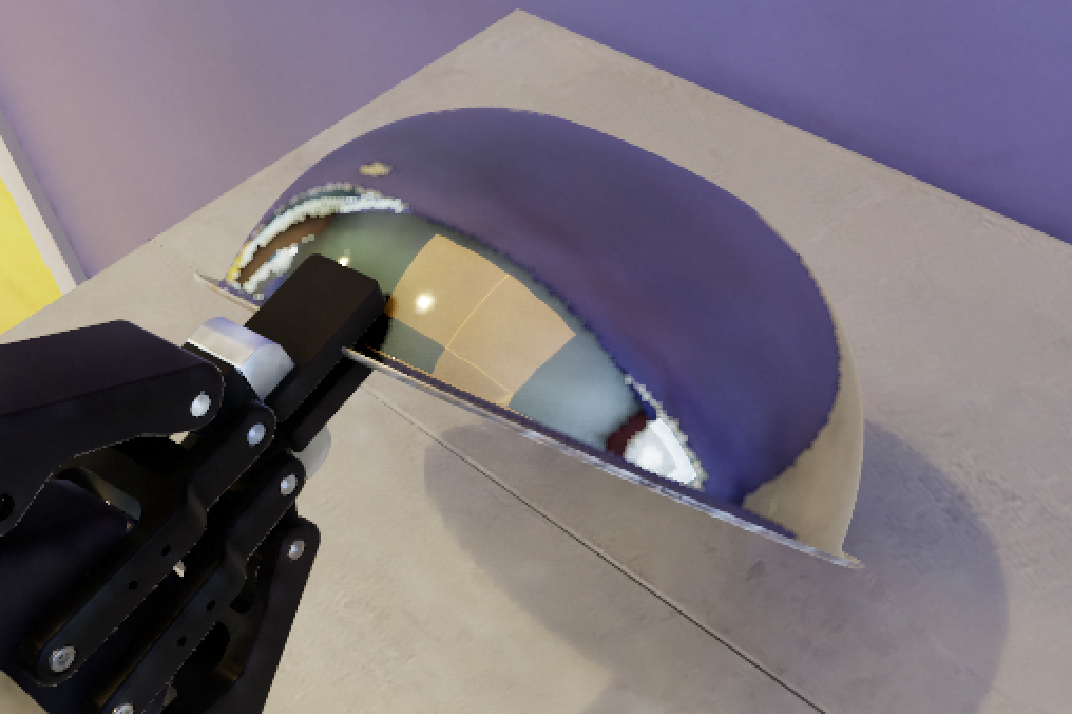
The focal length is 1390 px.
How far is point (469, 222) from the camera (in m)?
0.313
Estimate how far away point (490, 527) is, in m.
0.469
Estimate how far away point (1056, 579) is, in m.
0.428
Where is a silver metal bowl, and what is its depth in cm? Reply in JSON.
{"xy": [532, 301], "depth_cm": 30.4}
